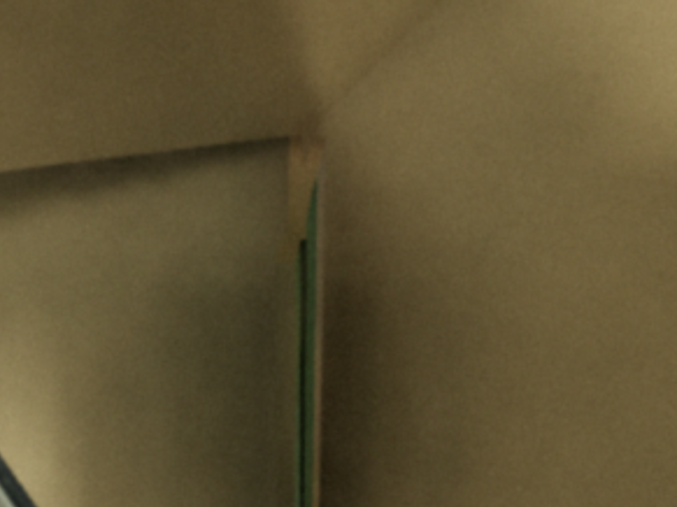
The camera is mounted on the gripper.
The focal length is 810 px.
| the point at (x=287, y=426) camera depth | 69 millimetres |
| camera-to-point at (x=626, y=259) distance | 109 millimetres |
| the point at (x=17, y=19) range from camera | 82 millimetres |
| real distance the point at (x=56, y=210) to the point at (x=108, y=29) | 31 millimetres |
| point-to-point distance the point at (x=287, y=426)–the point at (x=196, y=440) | 57 millimetres |
